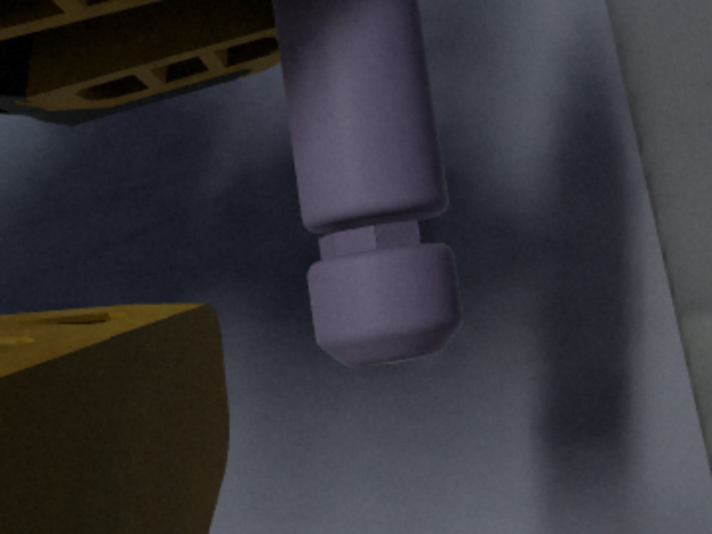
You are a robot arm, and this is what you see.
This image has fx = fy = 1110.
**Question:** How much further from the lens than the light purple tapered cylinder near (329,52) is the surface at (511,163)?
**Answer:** The surface at (511,163) sits 13.0 cm further back.

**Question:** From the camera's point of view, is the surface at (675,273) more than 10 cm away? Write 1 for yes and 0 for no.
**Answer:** 1

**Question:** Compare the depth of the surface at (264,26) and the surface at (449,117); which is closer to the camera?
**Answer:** The surface at (264,26) is closer to the camera.

